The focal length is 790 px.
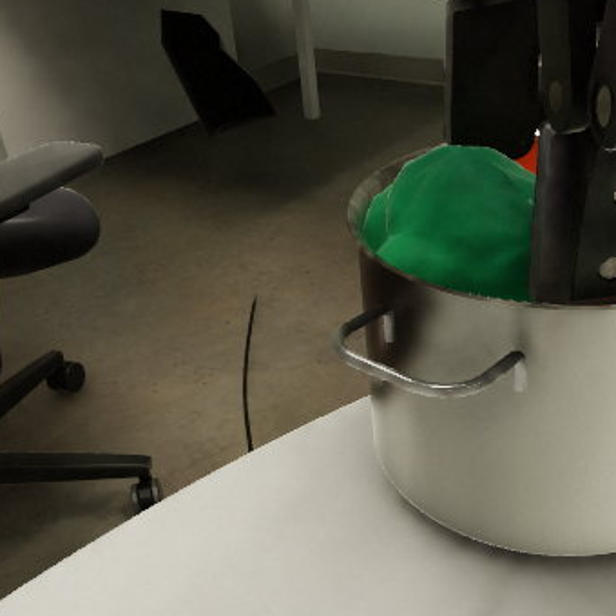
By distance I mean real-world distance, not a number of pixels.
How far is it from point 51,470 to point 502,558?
107.4 cm

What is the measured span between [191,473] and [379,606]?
113.5cm

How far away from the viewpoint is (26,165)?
877mm

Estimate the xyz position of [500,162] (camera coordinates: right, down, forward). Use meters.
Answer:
(0.041, -0.030, 0.167)

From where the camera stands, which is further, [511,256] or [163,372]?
[163,372]

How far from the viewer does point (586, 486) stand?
0.156 m

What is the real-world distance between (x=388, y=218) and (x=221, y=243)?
6.079 ft

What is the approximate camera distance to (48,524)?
3.929 ft

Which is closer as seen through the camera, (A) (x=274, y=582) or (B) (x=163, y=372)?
(A) (x=274, y=582)

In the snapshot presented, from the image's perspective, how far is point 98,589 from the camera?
178 mm

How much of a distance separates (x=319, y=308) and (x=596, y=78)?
5.162 ft

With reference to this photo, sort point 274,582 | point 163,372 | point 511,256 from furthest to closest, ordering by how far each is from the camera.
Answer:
1. point 163,372
2. point 274,582
3. point 511,256

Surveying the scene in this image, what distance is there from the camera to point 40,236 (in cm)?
96.8

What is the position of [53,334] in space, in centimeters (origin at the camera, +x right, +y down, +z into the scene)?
(-53.5, 5.9, 170.0)

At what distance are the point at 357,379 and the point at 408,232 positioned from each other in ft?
4.217

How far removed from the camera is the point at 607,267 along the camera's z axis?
13.3 cm

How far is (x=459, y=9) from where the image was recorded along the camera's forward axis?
0.577ft

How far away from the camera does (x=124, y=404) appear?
1448mm

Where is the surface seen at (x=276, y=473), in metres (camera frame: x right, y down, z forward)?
(-0.008, 0.044, 0.205)

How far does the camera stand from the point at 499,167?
160mm

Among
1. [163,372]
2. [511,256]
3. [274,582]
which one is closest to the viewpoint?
[511,256]
